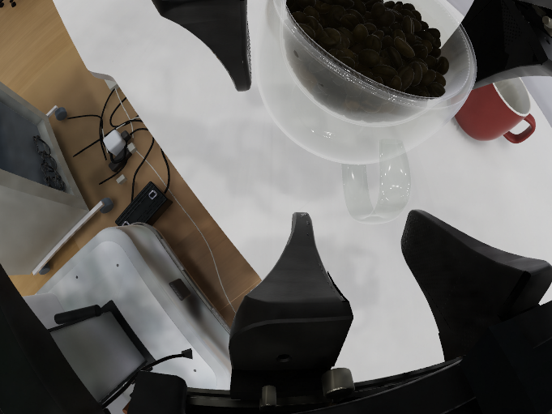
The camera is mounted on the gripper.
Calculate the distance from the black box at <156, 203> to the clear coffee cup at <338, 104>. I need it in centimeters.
Approx. 95.7 centimeters
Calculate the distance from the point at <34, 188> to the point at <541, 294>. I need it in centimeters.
Approx. 97.5 centimeters
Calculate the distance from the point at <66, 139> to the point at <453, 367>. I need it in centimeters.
Approx. 147.5 centimeters
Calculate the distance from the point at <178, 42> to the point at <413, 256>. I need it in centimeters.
Approx. 35.7 centimeters
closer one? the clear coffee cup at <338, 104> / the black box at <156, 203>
The clear coffee cup
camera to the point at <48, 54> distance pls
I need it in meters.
Approx. 1.096 meters
